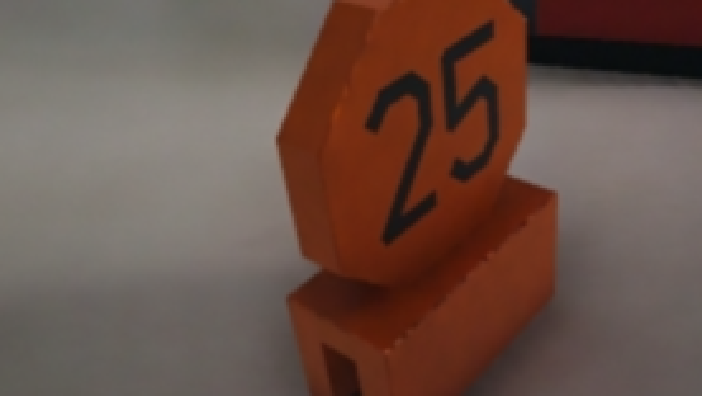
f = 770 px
If you stretched a string from the point at x=196, y=163 straight to the orange sign at x=427, y=168, how long would it be? A rough figure will do. 9 centimeters
Could you figure out which of the point at x=629, y=120 and the orange sign at x=427, y=168 is farther away? The point at x=629, y=120
What distance is there between the point at x=97, y=232 and the point at x=584, y=74? A rough figure will do. 12 centimeters
The point at x=584, y=74 vs the point at x=97, y=232, which is nearer the lens? The point at x=97, y=232
